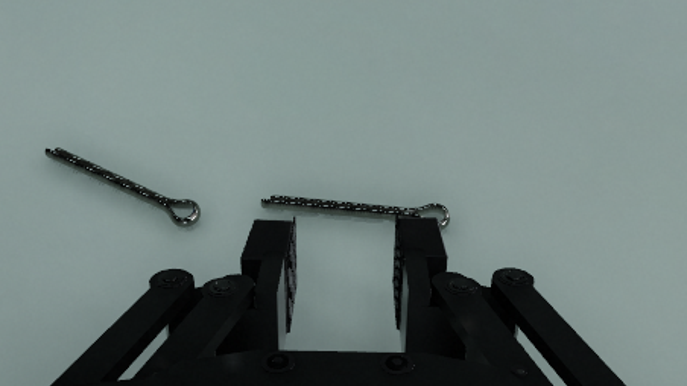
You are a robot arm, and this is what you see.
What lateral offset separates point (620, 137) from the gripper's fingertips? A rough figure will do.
8 cm right

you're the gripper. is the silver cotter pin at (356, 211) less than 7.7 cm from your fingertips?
yep

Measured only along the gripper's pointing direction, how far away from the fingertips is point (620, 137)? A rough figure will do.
7 cm

